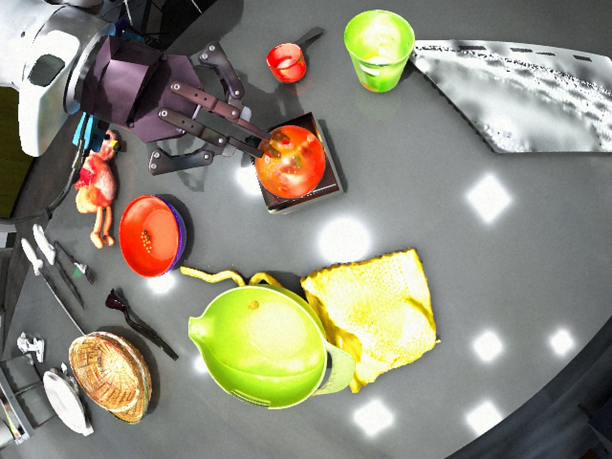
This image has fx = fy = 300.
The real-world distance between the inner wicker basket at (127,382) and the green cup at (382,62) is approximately 80 centimeters.
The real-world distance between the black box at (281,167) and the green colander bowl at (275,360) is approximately 31 centimeters.
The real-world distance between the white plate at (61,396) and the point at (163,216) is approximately 75 centimeters.
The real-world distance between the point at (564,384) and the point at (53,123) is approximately 213 centimeters.
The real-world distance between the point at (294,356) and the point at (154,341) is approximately 29 centimeters.
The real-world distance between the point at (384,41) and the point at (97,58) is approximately 37 centimeters.
